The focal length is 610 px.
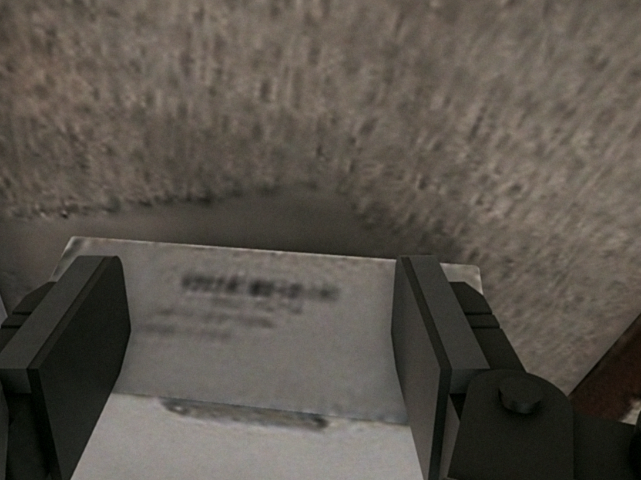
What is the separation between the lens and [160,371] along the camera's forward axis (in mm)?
114

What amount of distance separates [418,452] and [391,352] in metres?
0.03

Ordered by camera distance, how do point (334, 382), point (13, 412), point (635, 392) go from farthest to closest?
point (635, 392) → point (334, 382) → point (13, 412)

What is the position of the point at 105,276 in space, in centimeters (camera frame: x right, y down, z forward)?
(-3.8, 0.6, 10.5)

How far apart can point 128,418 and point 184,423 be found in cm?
1.1

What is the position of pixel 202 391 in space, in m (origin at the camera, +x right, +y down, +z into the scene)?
(-0.022, 0.028, 0.112)

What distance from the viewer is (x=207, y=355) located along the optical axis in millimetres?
117

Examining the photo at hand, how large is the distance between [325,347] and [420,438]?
31mm

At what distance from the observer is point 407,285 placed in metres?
0.10

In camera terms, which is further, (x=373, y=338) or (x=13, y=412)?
(x=373, y=338)

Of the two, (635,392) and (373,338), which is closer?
(373,338)

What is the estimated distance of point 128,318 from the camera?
0.12m

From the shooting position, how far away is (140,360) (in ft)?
0.38

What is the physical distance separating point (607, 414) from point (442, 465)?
0.380 ft

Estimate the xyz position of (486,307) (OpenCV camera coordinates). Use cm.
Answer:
(2.8, 1.1, 10.3)

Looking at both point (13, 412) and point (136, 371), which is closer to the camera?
point (13, 412)

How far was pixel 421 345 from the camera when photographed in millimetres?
92

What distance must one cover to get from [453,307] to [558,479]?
0.115 ft

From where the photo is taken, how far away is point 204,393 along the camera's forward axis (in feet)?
0.37

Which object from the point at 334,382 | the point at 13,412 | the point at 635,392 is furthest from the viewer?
the point at 635,392

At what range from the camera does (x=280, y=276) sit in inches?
5.20

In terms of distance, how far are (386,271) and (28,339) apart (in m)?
0.07

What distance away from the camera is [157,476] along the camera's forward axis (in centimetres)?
13.8
